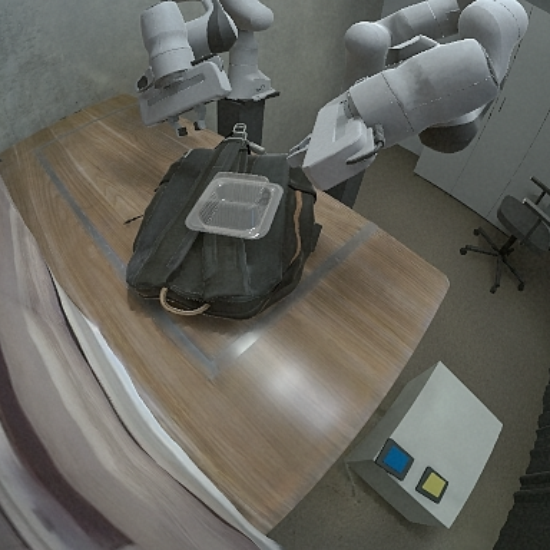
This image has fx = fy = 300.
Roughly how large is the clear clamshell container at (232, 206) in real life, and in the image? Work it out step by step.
Real span: about 12.5 cm
Opposite edges: (199, 198), (276, 210)
Apparent span = sqrt((276 - 199)^2 + (210 - 198)^2) = 78 px
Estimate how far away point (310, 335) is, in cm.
45.6
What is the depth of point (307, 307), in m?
0.49
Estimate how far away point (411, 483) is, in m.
0.76
